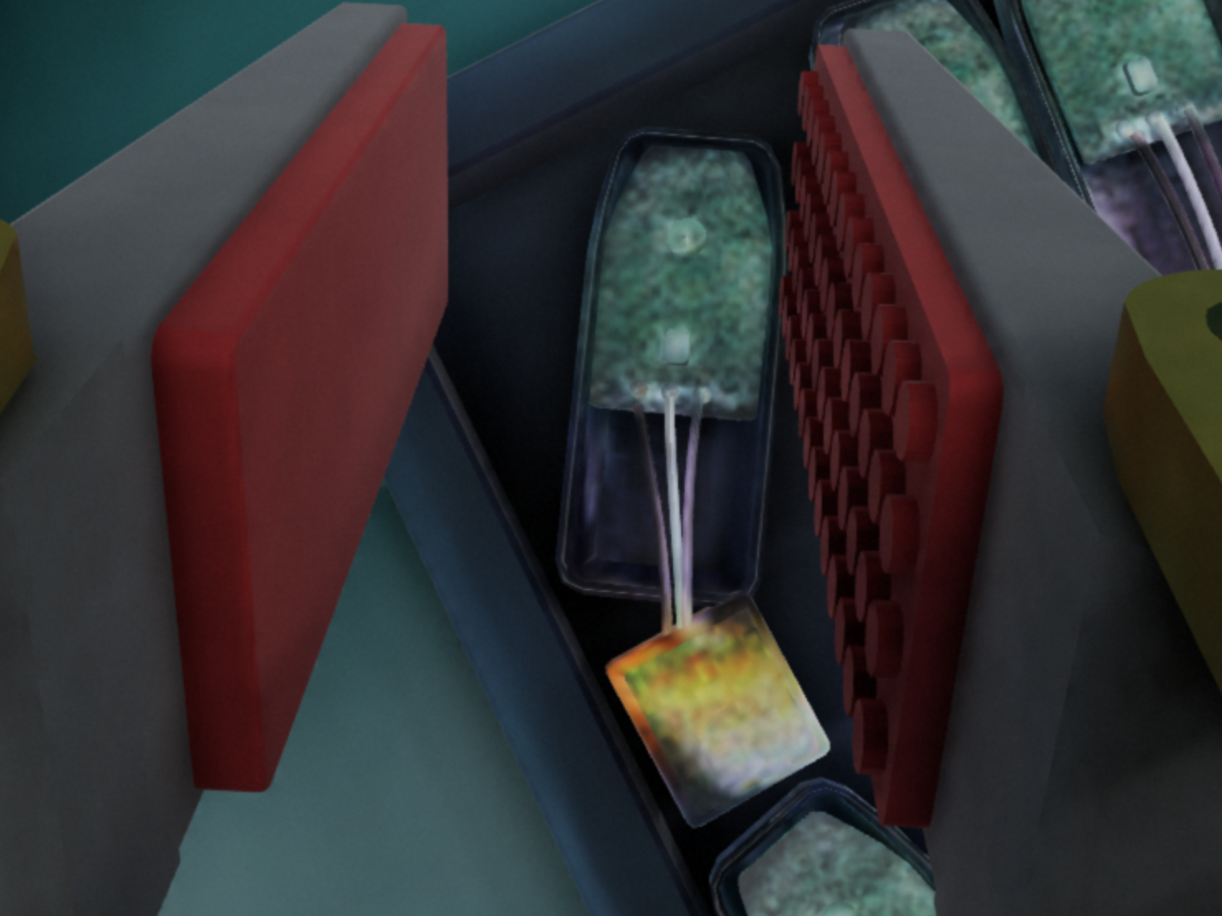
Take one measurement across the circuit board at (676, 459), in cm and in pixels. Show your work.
Real size ≈ 6.7 cm
Endpoints: (650, 127), (706, 823)
Size in the image = √((706 − 650)² + (823 − 127)²) = 698 px
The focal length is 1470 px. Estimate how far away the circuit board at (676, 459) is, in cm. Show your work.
Depth = focal length × real size ÷ size in the image = 1470 × 6.7 ÷ 698 = 14.1 cm
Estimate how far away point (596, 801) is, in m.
0.14
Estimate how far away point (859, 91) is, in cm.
9.1
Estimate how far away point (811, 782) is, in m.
0.14
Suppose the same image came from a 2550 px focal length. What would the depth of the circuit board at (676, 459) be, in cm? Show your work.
Depth = focal length × real size ÷ size in the image = 2550 × 6.7 ÷ 698 = 24.5 cm
